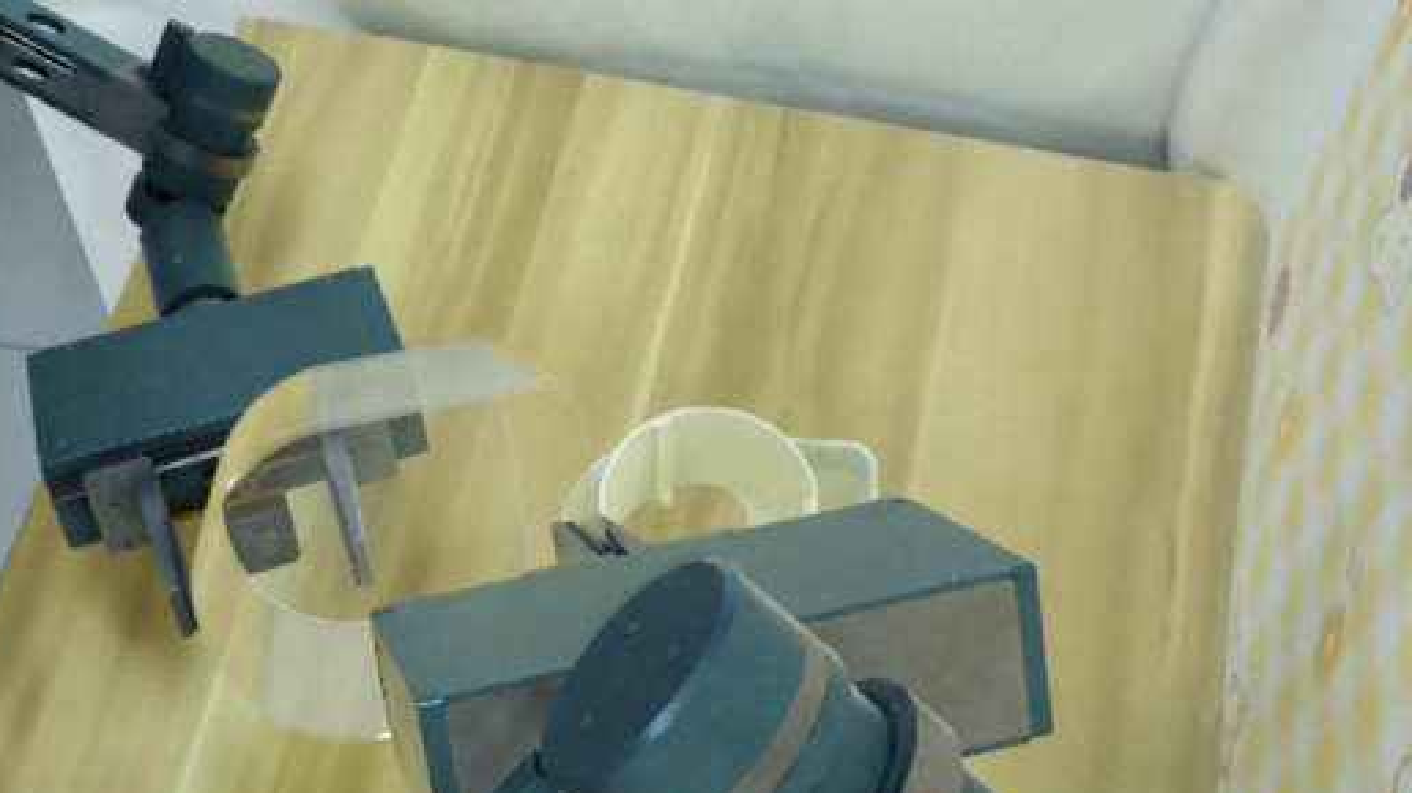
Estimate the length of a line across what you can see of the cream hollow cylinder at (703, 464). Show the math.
Physical span ~ 7.7 cm
Endpoints: (604, 467), (806, 461)
Span in the image = sqrt((806 - 604)**2 + (467 - 461)**2) = 202 px
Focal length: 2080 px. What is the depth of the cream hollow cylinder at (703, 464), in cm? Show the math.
Depth = focal length * physical span / span in the image = 2080 * 7.7 / 202 = 79.3 cm
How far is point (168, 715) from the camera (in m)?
0.993
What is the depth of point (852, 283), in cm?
110.1
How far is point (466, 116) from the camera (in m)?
1.165
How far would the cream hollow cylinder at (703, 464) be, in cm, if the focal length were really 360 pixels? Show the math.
Depth = focal length * physical span / span in the image = 360 * 7.7 / 202 = 13.7 cm
